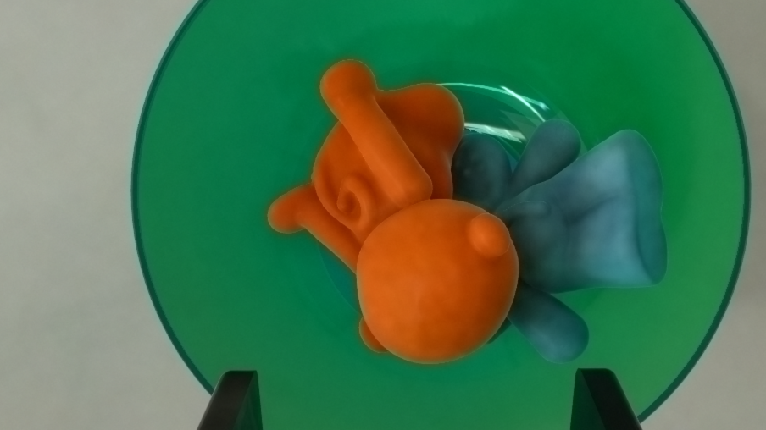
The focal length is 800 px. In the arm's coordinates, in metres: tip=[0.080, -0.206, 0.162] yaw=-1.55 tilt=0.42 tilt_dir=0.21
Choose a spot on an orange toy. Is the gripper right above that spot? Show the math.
Orange toy: pixel (391, 146)
Going straight down, the gripper lands at: (439, 361)
Error right in the image ≈ -0.012 m
Error up in the image ≈ 0.060 m
Image right, in the arm's axes = (cos(yaw), sin(yaw)) = (cos(-1.55), sin(-1.55)) = (0.021, -1.000)
Image up, in the arm's axes = (-sin(yaw), cos(yaw)) = (1.000, 0.021)
Move = error right · image right + error up · image up = -0.012 · (0.021, -1.000) + 0.060 · (1.000, 0.021) = (0.060, 0.013) m
Target = tip + move = (0.080, -0.206) + (0.060, 0.013) = (0.140, -0.193) m
Distance to move = √(0.060² + 0.013²) = 0.061 m
Lined up (within 0.02 m)? 0.061 ≥ 0.02, so no
